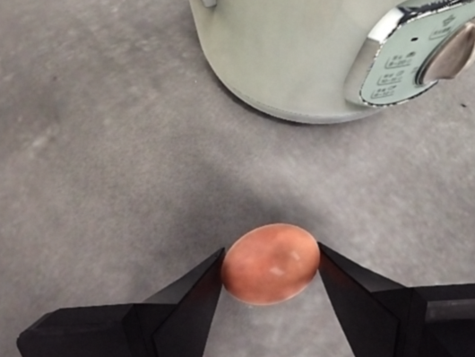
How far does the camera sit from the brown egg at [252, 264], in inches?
3.9
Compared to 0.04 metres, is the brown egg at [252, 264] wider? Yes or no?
Yes
